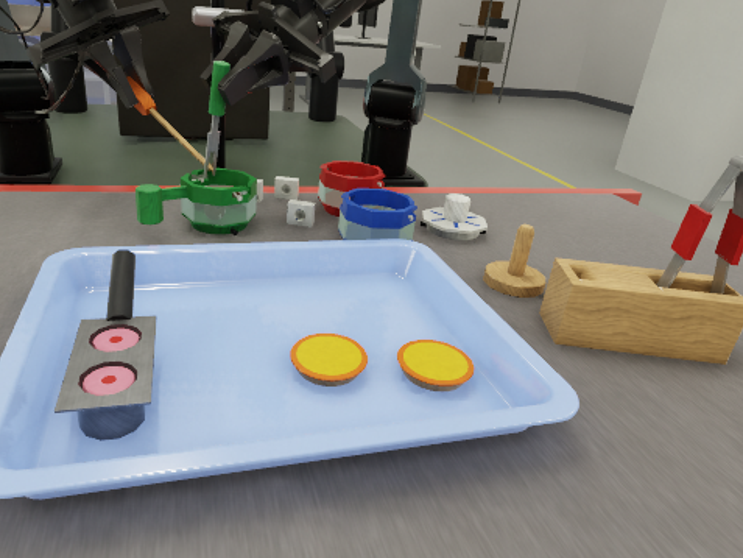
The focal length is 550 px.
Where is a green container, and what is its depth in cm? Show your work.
Location: (212, 201)
Opposite edges: (135, 196), (255, 203)
Apparent span = √((255 - 135)² + (203 - 196)²) = 120 px
Actual span ≈ 12.4 cm
Depth = focal length · actual span / apparent span = 550 · 12.4 / 120 = 56.8 cm
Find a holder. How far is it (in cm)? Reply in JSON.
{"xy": [633, 304], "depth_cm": 42.9}
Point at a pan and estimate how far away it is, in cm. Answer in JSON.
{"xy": [103, 412], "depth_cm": 30.1}
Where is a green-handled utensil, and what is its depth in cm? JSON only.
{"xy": [223, 67], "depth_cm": 54.1}
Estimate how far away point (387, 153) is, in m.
0.939
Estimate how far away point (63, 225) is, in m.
0.583
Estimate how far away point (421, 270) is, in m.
0.511
